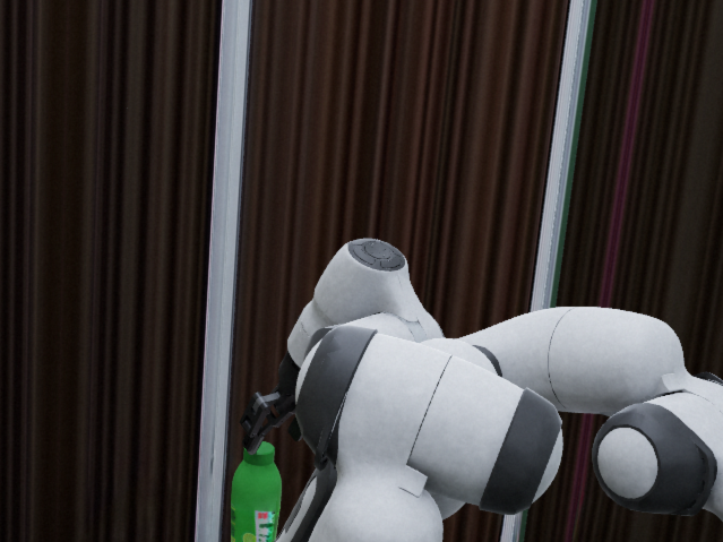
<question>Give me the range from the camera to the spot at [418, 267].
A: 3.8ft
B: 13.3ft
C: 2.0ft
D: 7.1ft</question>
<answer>D: 7.1ft</answer>
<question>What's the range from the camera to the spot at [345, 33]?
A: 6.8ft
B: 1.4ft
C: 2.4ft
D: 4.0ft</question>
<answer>A: 6.8ft</answer>
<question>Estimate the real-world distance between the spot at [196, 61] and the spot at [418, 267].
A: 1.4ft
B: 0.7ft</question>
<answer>A: 1.4ft</answer>
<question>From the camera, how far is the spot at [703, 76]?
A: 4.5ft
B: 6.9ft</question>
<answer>B: 6.9ft</answer>
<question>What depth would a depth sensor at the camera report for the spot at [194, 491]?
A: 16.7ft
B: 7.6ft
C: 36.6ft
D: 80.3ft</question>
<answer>B: 7.6ft</answer>
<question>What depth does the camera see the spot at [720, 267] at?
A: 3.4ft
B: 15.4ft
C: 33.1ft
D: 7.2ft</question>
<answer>D: 7.2ft</answer>
